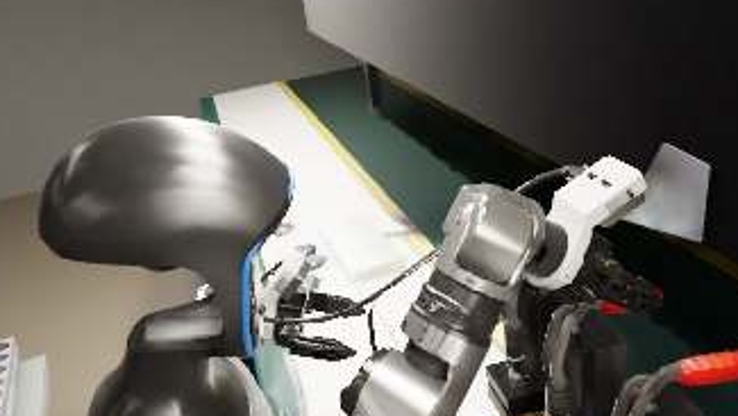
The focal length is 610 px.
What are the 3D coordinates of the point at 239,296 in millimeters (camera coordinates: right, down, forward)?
(-72, 50, 338)

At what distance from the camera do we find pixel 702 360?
0.46 metres

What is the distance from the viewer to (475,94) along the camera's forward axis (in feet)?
2.95

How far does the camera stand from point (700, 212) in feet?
1.68

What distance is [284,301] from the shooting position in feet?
2.41

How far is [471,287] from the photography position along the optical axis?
42.2 centimetres

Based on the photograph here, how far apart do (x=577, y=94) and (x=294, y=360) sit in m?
0.60

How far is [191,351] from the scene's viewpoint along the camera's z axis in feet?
1.19

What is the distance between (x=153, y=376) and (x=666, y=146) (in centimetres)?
45.1

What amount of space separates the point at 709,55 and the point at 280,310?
1.659 feet

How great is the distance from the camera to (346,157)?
6.039 feet

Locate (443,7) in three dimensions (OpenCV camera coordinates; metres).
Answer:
(0.112, -0.298, 0.936)

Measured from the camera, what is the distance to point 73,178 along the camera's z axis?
312 mm

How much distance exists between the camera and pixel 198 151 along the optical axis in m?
0.33

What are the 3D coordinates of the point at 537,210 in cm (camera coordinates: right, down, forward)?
(13.2, 0.3, 48.5)
